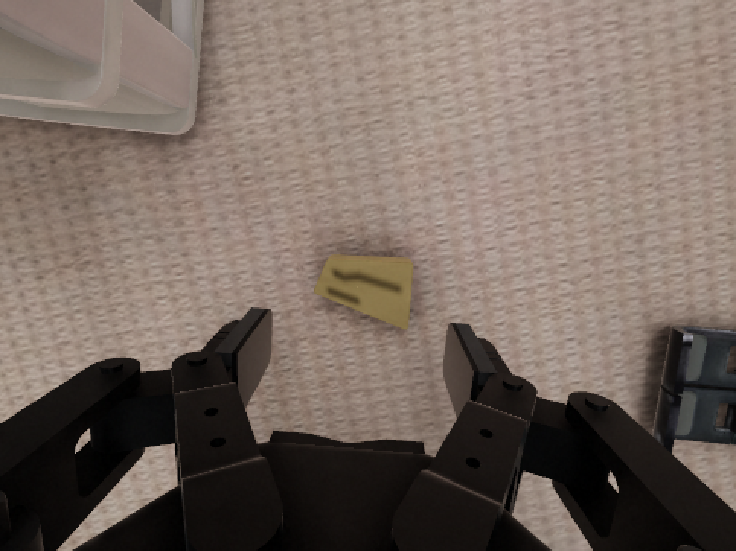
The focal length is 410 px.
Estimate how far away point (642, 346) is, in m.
0.211
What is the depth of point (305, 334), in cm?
21.3
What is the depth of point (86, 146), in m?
0.204
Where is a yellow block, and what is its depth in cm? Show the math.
Position in the image: (354, 286)
Edge pixels: (326, 261), (411, 295)
Size in the image = √((411 - 326)² + (295 - 261)²) = 92 px
Real size ≈ 4.3 cm
Depth = focal length × real size / size in the image = 410 × 4.3 / 92 = 19.2 cm
